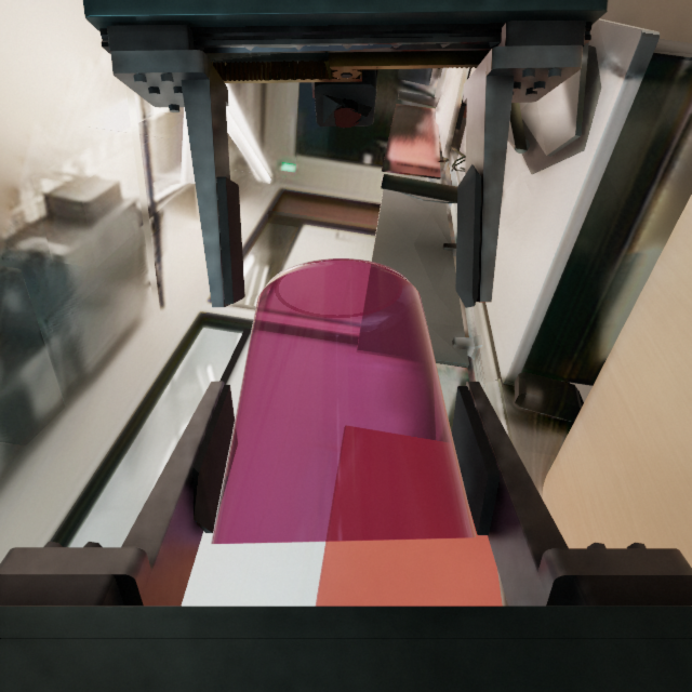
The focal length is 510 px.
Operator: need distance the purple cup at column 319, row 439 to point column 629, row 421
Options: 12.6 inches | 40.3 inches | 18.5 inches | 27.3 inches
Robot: 27.3 inches
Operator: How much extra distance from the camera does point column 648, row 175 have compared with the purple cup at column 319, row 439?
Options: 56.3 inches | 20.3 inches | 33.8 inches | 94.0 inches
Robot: 33.8 inches
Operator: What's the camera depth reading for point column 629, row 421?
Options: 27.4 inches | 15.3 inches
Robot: 27.4 inches
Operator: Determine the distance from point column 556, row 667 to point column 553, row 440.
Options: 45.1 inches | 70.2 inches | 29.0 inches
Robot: 45.1 inches
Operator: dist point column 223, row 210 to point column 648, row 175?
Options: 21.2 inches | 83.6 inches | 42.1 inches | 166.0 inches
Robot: 42.1 inches
